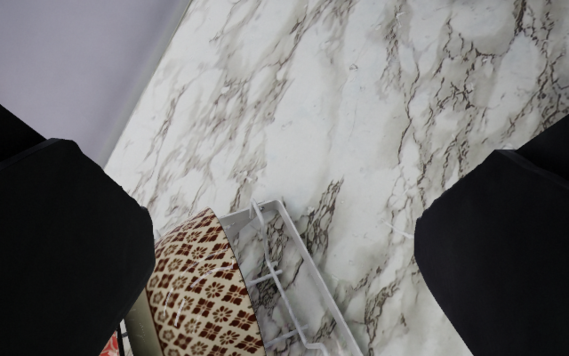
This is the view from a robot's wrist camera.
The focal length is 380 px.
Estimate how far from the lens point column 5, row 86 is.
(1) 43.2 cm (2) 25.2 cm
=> 1
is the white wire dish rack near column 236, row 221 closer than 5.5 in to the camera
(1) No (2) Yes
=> 1
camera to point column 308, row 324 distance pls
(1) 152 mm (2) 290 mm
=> 2
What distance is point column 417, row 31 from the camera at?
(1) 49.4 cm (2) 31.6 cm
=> 2
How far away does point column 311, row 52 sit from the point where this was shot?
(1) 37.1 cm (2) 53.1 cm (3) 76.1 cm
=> 1
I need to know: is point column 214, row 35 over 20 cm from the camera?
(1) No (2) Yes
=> 2
